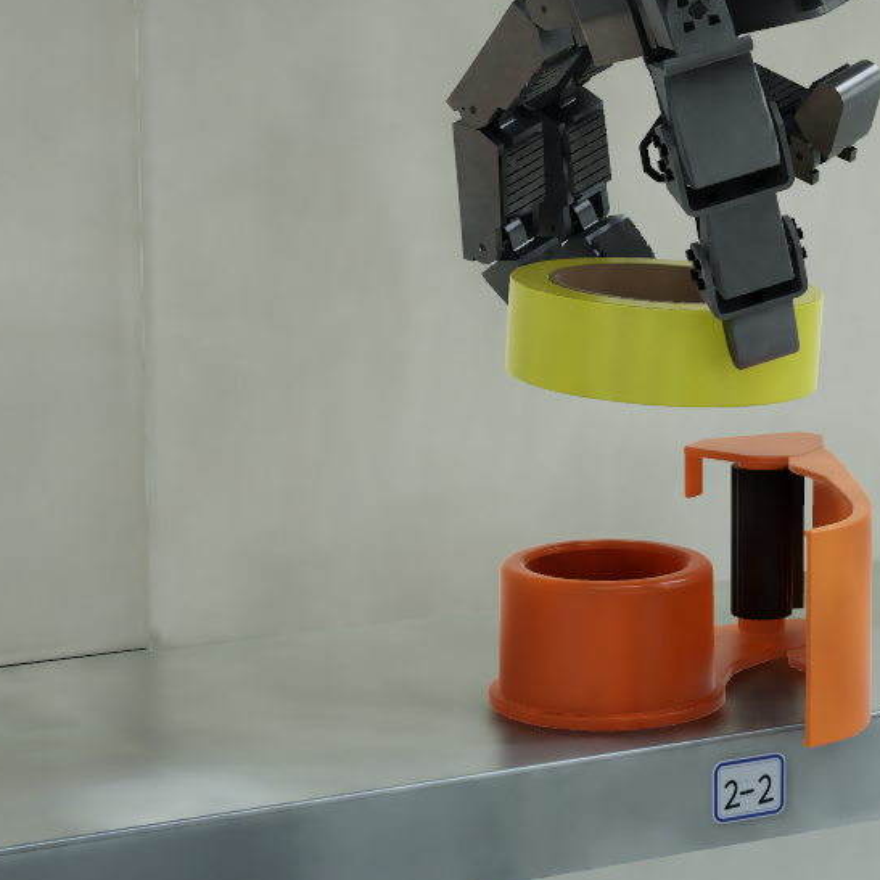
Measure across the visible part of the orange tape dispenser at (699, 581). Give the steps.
Physical span ≈ 12.7 cm
Edge pixels: (500, 566), (871, 594)
Span in the image = √((871 - 500)² + (594 - 566)²) = 372 px
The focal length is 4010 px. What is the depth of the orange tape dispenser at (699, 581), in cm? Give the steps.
Distance = focal length × physical span / span in the image = 4010 × 12.7 / 372 = 136.9 cm
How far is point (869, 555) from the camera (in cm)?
131.1
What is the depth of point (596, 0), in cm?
129.8
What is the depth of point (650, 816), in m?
1.30
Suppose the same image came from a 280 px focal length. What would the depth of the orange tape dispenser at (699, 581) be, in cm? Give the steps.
Distance = focal length × physical span / span in the image = 280 × 12.7 / 372 = 9.6 cm
